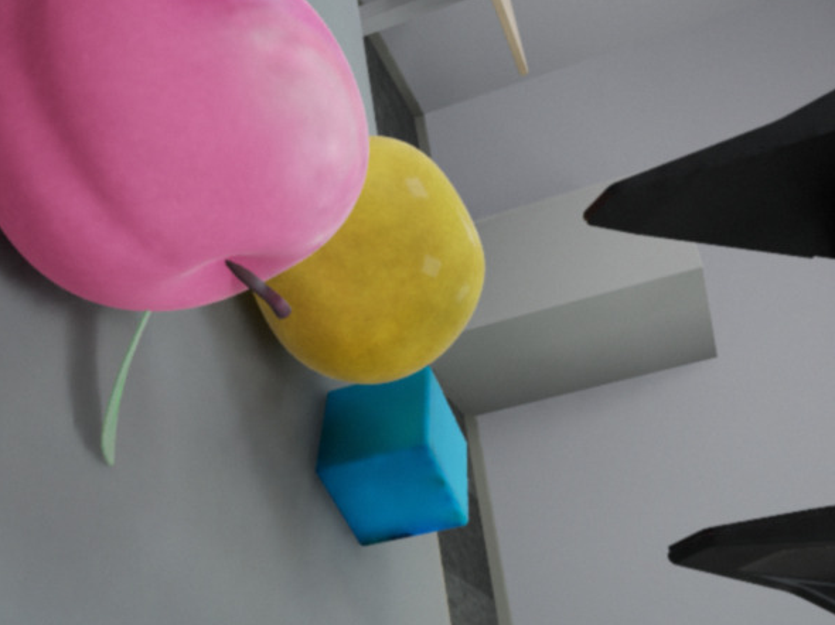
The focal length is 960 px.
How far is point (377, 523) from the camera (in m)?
0.319
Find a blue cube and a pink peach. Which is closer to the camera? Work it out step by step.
Blue cube: at (399, 439), depth ≈ 30.2 cm
Pink peach: at (154, 116), depth ≈ 15.6 cm
Compare the depths: 15.6 < 30.2
Closer: pink peach
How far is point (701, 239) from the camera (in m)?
0.225
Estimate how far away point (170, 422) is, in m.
0.229
